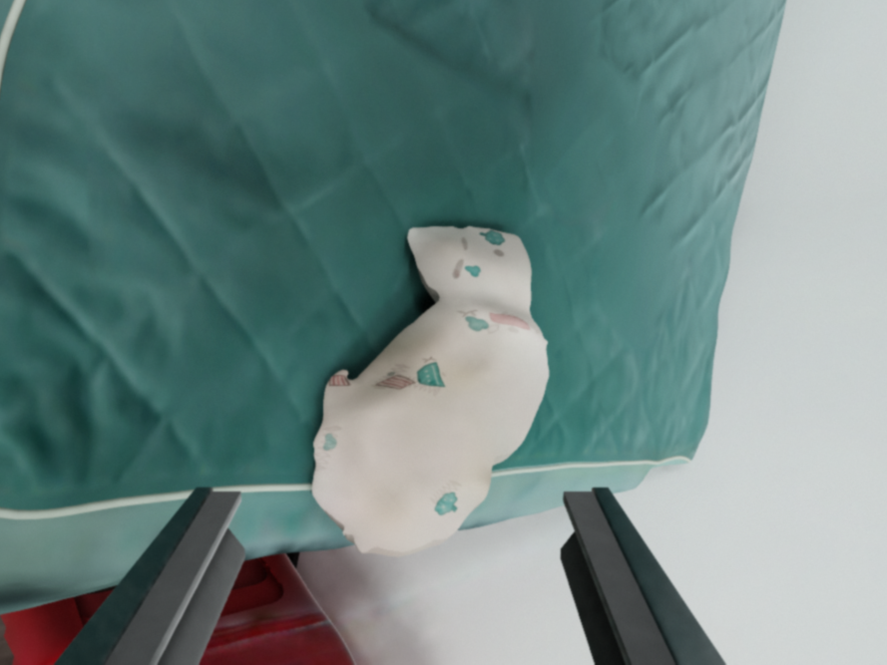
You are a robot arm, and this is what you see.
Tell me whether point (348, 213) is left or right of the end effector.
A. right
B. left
B. left
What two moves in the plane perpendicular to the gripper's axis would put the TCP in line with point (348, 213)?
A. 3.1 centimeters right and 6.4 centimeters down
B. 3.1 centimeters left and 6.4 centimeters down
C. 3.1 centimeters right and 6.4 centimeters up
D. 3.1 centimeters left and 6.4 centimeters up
D. 3.1 centimeters left and 6.4 centimeters up
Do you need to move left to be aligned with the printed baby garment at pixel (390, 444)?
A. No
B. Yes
B. Yes
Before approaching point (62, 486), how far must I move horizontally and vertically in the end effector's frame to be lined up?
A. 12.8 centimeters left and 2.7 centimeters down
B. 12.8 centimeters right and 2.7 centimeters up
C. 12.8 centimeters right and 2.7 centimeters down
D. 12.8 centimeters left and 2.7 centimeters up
A. 12.8 centimeters left and 2.7 centimeters down
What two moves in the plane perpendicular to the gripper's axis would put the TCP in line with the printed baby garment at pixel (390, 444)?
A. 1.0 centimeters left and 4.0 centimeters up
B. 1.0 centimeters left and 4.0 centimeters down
B. 1.0 centimeters left and 4.0 centimeters down
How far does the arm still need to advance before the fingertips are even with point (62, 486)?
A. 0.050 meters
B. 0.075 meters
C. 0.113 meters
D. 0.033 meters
A. 0.050 meters
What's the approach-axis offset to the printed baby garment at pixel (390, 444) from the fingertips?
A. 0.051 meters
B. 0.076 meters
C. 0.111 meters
C. 0.111 meters
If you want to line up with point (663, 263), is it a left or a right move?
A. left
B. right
B. right
